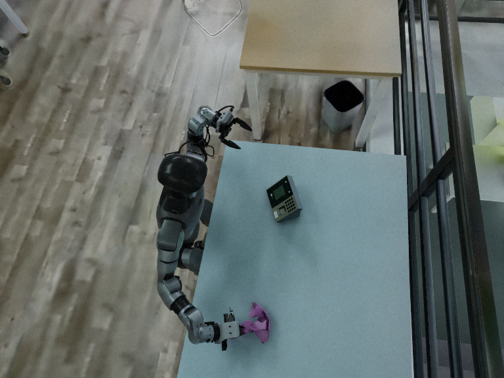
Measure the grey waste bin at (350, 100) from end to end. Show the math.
Real span ≈ 31.0 cm
Opposite edges: (324, 120), (357, 87)
Span in pixels = √((357 - 324)² + (120 - 87)²) = 47 px
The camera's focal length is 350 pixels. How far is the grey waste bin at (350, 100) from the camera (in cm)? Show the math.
Depth = focal length × real span / span in pixels = 350 × 31.0 / 47 = 230.9 cm
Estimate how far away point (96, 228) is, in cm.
232.0
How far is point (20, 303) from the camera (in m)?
2.154
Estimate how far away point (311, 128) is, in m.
2.511
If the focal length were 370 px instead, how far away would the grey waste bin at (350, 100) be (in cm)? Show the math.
Depth = focal length × real span / span in pixels = 370 × 31.0 / 47 = 244.0 cm
